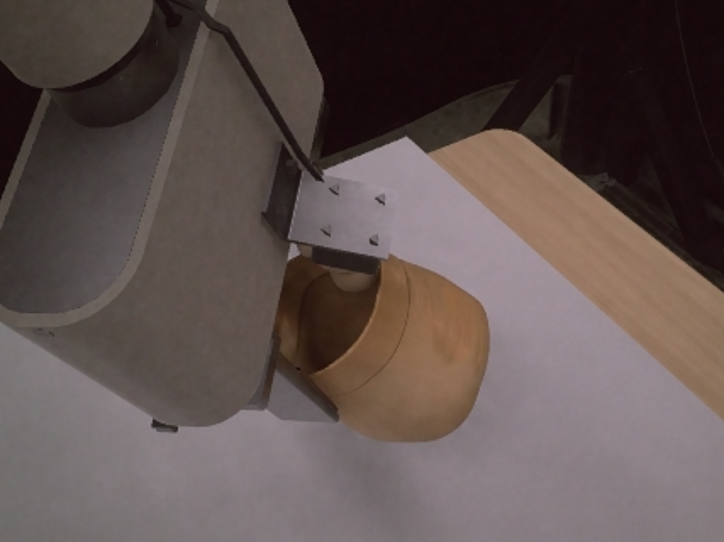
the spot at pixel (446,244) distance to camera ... 61cm
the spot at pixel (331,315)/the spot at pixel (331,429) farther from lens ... the spot at pixel (331,429)
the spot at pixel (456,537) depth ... 46cm
